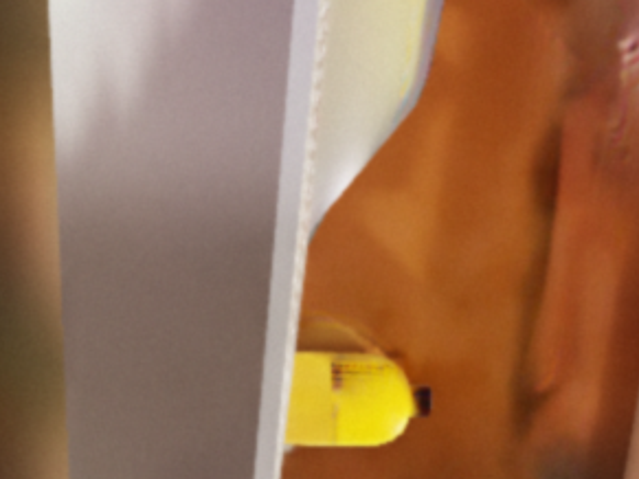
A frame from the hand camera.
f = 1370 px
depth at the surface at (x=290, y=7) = 3.3 inches
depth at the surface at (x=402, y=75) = 9.1 inches
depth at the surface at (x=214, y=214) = 3.6 inches
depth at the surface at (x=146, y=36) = 3.3 inches
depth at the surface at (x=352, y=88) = 8.2 inches
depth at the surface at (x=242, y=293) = 3.7 inches
